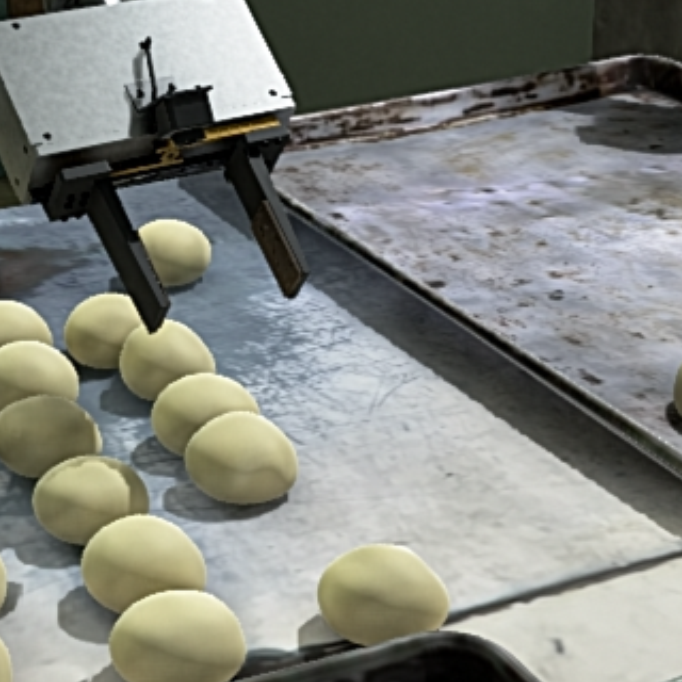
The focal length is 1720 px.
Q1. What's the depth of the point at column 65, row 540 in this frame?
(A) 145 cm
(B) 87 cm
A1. (B)

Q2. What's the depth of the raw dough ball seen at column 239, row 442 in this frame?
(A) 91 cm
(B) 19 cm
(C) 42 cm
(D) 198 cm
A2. (A)

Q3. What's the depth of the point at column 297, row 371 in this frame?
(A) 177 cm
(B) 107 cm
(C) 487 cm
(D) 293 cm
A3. (B)

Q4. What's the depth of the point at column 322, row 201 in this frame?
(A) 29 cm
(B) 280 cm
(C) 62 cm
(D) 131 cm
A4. (D)

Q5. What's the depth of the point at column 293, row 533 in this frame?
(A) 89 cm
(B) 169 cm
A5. (A)

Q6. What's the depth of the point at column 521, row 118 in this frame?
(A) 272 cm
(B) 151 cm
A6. (B)

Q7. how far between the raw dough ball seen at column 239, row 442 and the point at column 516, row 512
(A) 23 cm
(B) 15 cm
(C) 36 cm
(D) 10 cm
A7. (B)

